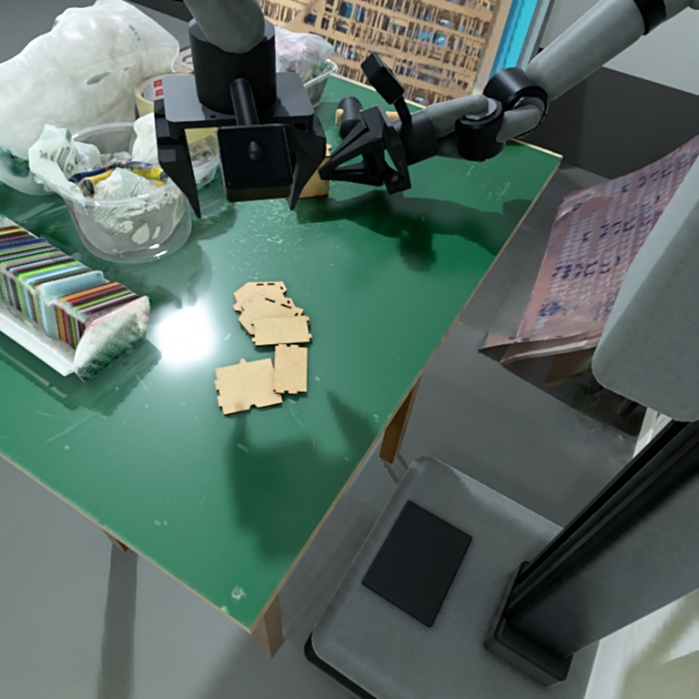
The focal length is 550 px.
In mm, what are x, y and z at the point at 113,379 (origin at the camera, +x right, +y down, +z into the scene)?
(-219, 28, 511)

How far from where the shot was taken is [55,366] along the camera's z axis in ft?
1.594

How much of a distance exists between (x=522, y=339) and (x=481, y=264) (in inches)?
39.60

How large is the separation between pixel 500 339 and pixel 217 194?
1.154 meters

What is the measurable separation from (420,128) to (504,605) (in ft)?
2.641

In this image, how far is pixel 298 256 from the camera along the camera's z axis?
636mm

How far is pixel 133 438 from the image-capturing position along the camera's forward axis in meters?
0.475

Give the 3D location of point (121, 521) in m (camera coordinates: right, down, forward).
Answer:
(-0.178, 0.134, 0.428)

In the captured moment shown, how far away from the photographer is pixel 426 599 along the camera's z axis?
1.034 meters

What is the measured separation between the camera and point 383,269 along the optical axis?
632 mm

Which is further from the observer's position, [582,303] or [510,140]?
[582,303]

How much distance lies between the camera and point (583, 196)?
2.139 meters

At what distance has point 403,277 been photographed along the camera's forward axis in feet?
2.057

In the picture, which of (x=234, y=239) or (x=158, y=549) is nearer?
(x=158, y=549)

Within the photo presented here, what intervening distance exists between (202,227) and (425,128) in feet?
0.950

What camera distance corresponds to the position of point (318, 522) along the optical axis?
439 mm
